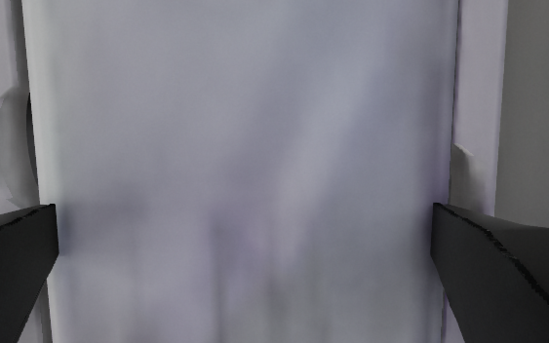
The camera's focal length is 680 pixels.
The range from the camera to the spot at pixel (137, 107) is 4.8 in.
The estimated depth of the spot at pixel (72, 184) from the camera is 4.9 in.
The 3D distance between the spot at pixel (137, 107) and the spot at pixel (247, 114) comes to 0.8 in.
